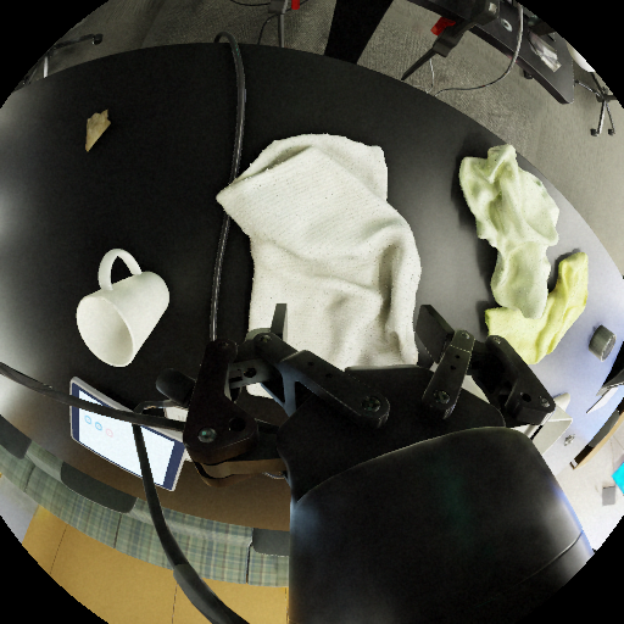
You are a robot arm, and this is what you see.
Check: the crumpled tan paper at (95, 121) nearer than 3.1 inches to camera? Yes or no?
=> No
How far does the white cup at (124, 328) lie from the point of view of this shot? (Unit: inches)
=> 10.2 inches
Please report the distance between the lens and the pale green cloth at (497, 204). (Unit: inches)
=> 9.6 inches
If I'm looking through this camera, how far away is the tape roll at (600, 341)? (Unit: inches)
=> 14.2 inches
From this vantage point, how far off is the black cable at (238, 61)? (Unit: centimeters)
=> 16.3 centimeters
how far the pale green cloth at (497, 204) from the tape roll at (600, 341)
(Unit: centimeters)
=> 57.9 centimeters
